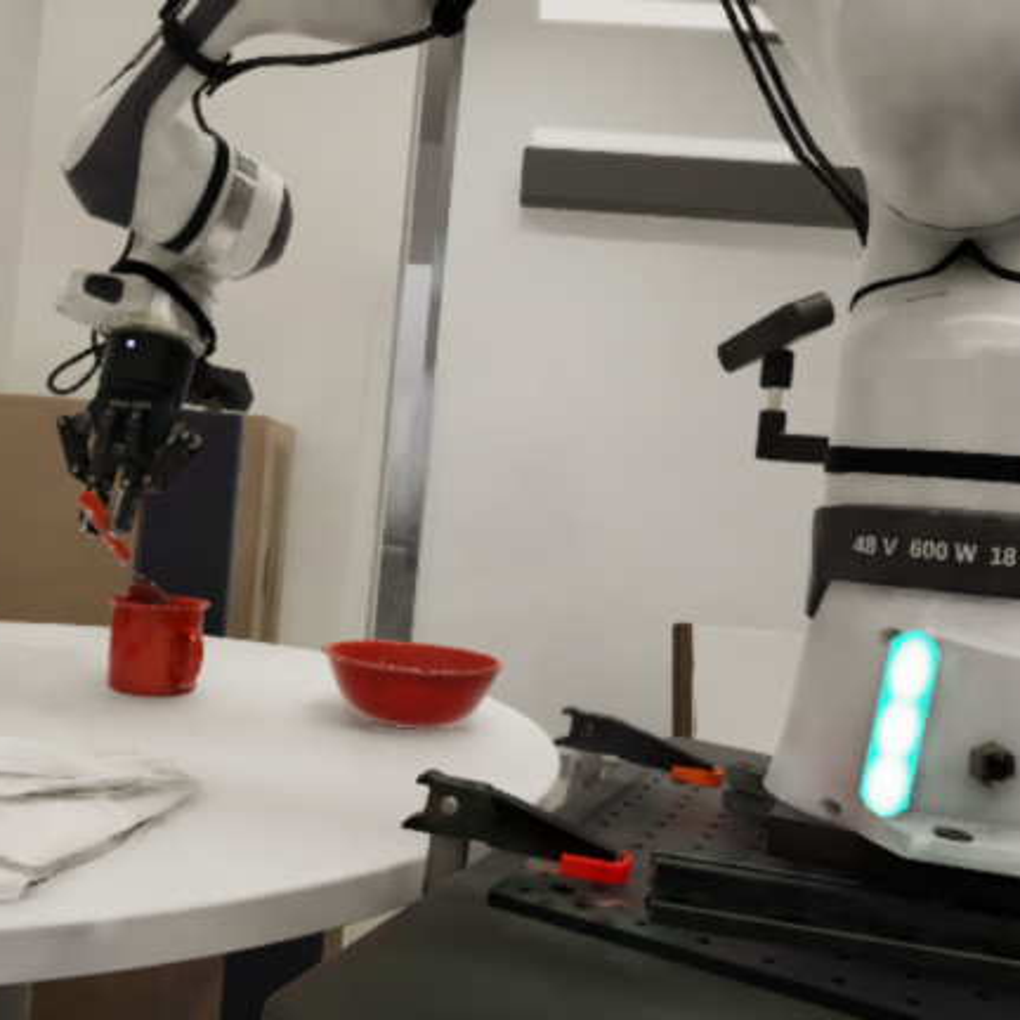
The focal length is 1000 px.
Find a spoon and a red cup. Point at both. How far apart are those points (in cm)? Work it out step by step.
Spoon: at (88, 504), depth: about 80.9 cm
Red cup: at (140, 631), depth: about 87.8 cm
Offset across the image: about 11.3 cm
Depth offset = 87.8 - 80.9 = 6.9 cm
Total distance = sqrt(offset across the image^2 + depth offset^2) = sqrt(11.3^2 + 6.9^2) = 13.2 cm
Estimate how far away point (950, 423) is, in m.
0.432
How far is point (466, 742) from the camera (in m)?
0.825
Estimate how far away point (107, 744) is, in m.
0.715
